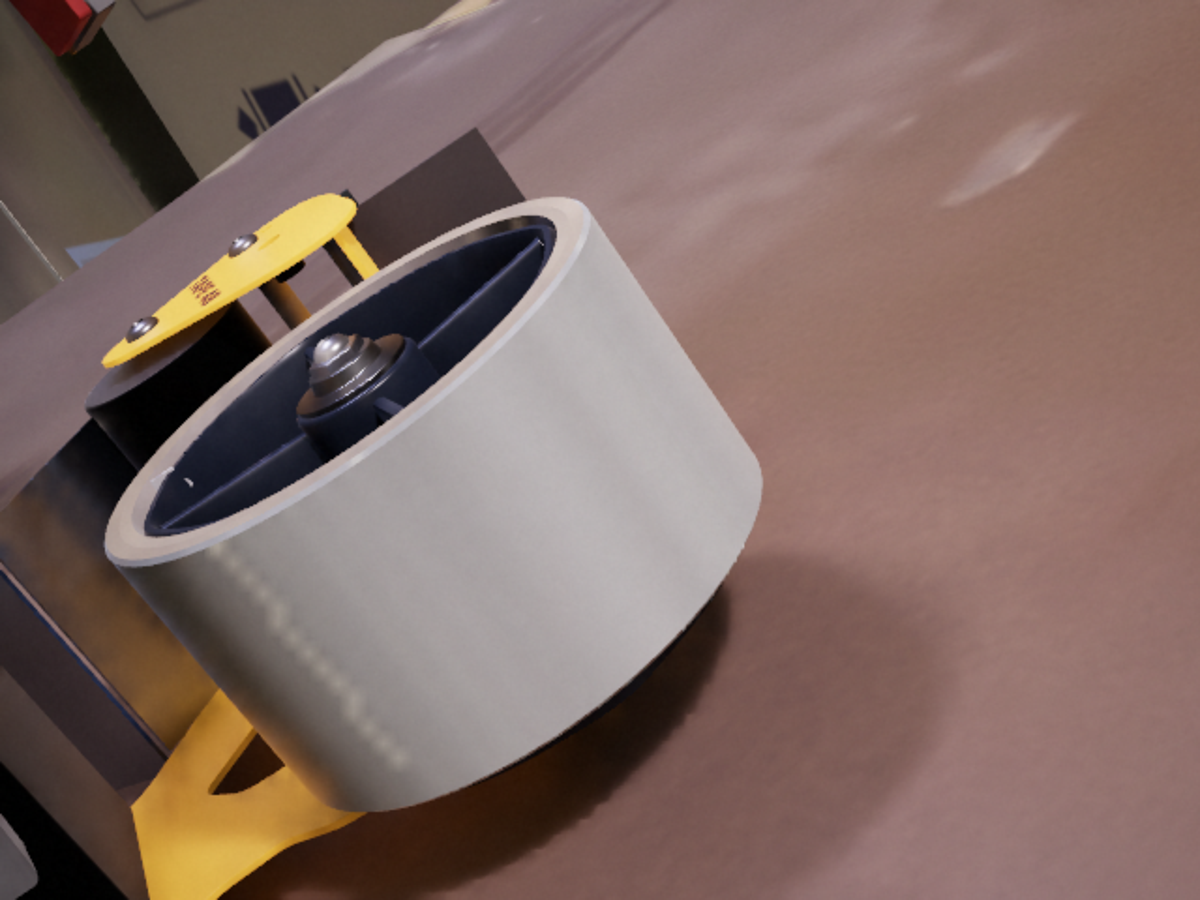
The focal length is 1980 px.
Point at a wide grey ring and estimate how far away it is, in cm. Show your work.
Location: (554, 539)
Edge pixels: (220, 687), (678, 344)
Apparent size = √((678 − 220)² + (687 − 344)²) = 572 px
True size ≈ 8.1 cm
Depth = focal length × true size / apparent size = 1980 × 8.1 / 572 = 28.0 cm
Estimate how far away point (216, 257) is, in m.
0.717
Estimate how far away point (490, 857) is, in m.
0.300
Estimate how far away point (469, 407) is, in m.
0.257
